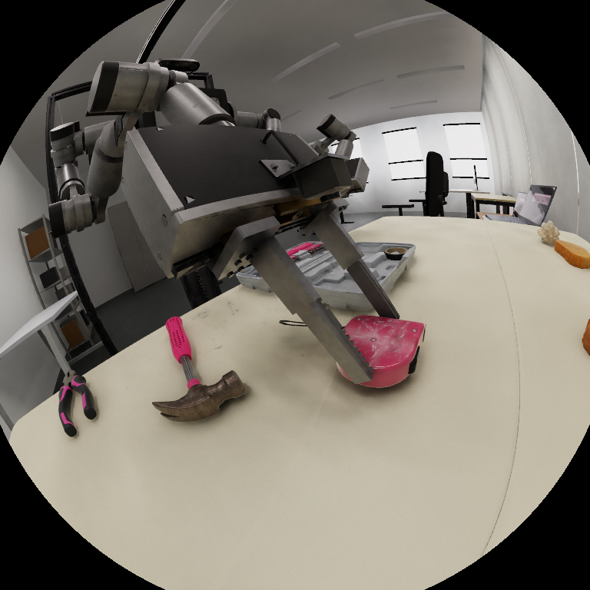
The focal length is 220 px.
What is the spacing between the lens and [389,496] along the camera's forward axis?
2.61 inches

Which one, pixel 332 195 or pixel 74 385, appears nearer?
pixel 332 195

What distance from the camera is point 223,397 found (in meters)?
0.139

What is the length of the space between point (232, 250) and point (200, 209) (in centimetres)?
2.4

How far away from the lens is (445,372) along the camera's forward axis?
123 millimetres

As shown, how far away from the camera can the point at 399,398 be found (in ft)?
0.391

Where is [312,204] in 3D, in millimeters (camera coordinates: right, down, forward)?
(11, -57, 133)

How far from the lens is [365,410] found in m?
0.119

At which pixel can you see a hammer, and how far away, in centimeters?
(190,409), 12.5 centimeters

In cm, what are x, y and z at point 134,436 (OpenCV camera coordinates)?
(-12.6, 11.1, 11.6)

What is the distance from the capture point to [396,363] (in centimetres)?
11.5

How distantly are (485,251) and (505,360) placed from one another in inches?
11.57

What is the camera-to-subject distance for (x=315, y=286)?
24.9cm

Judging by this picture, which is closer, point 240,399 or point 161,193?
point 161,193

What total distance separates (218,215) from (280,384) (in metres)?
0.124

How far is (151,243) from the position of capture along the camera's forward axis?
3.72 inches

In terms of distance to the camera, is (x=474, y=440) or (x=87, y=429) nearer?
(x=474, y=440)

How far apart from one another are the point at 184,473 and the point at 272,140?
236 mm
